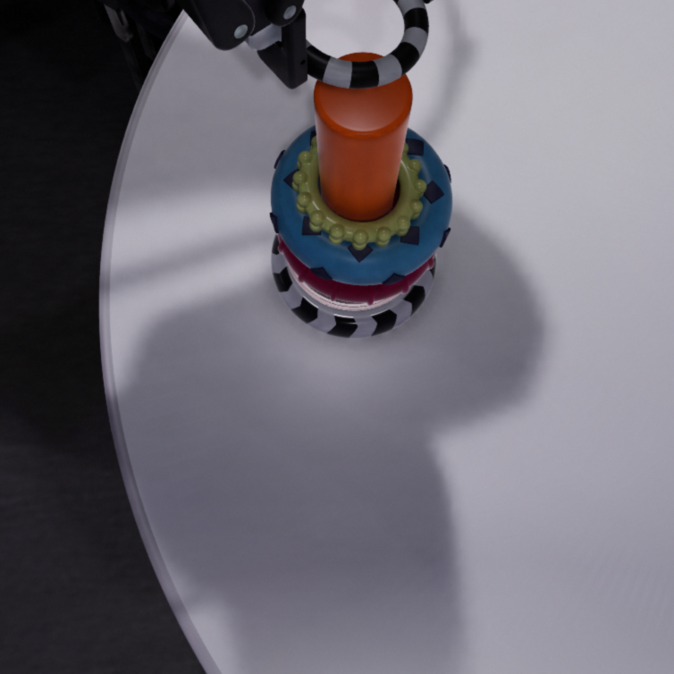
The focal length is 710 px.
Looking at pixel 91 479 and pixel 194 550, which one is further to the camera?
pixel 91 479

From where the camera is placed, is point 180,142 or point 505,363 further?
point 180,142

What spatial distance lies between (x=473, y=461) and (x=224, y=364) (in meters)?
0.167

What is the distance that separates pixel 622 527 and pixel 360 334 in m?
0.195

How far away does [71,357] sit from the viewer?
156.1 cm

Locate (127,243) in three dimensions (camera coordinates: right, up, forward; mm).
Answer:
(-141, 63, 478)

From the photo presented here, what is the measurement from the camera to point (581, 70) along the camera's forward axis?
1.710 feet

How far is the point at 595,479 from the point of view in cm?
43.4

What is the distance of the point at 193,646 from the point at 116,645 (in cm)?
112.8

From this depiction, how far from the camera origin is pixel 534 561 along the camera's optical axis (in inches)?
16.54

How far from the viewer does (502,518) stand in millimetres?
427

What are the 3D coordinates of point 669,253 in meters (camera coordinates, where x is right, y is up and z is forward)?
(0.224, 0.056, 0.479)

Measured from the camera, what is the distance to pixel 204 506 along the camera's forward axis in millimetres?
428

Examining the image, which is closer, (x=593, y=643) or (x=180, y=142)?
(x=593, y=643)

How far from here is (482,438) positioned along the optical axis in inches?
17.37

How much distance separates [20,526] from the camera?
4.768 feet

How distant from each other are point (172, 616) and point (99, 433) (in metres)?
0.405
